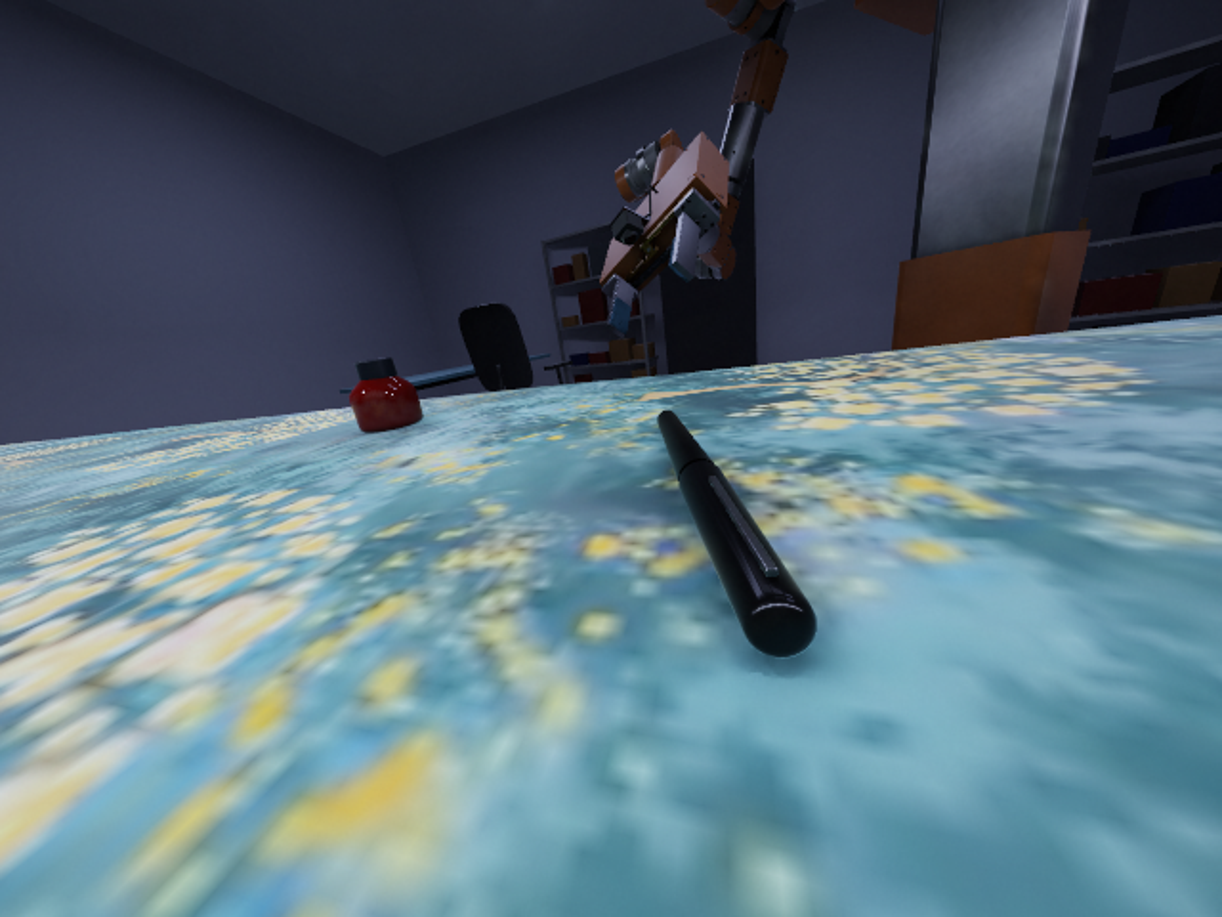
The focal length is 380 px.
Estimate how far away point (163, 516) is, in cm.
16.2
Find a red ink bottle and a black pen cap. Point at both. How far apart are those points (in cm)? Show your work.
Red ink bottle: pixel (390, 413), depth ≈ 27.9 cm
Black pen cap: pixel (718, 505), depth ≈ 7.7 cm
Difference in the image plane ≈ 18.9 cm
Depth difference = 27.9 - 7.7 = 20.2 cm
Straight-line distance = √(difference in the image plane² + depth difference²) = √(18.9² + 20.2²) = 27.7 cm
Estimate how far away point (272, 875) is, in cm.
4.0
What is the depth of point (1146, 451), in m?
0.10
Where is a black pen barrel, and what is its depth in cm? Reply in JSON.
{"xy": [688, 451], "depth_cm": 11.2}
